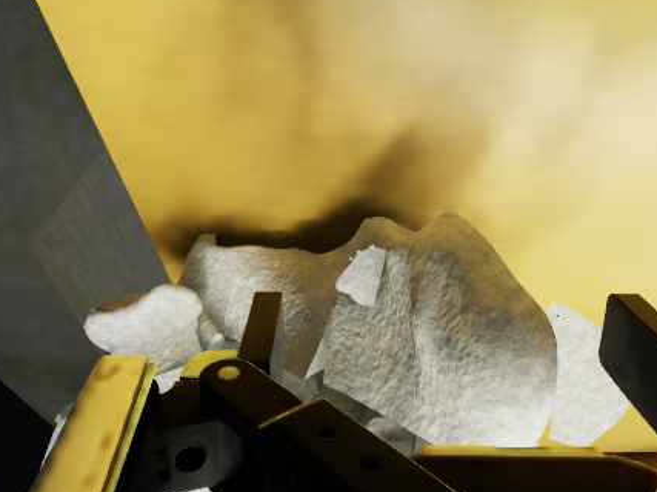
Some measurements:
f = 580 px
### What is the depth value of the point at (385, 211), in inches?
10.0 inches from the camera.

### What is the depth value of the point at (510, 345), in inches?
5.4 inches from the camera.

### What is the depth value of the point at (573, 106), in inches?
8.0 inches from the camera.

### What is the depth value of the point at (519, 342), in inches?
5.4 inches from the camera.

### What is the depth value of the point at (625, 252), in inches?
10.4 inches from the camera.

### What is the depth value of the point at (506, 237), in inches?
10.3 inches from the camera.

